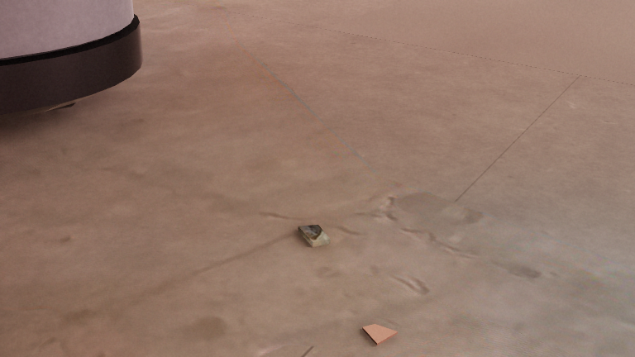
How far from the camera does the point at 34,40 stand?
1.708 ft

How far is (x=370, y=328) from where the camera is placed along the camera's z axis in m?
0.363

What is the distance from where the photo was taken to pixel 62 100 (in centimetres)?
54.9

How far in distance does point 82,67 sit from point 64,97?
0.031 metres

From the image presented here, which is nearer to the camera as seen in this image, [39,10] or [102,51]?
[39,10]

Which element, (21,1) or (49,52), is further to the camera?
(49,52)

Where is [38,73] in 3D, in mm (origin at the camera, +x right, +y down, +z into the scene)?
(-231, -87, 528)

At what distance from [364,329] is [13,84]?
1.163 ft

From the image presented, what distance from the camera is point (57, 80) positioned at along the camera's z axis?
54.0cm

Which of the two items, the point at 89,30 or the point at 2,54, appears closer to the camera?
the point at 2,54

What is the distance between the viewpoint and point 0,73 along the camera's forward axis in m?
0.509

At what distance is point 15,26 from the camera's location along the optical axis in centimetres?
50.7

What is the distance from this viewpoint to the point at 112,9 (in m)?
0.585

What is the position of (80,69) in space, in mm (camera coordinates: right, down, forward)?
(-206, -95, 555)

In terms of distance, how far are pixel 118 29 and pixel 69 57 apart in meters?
0.072

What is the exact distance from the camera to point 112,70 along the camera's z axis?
0.589 m

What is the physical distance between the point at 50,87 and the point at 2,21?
0.210 feet
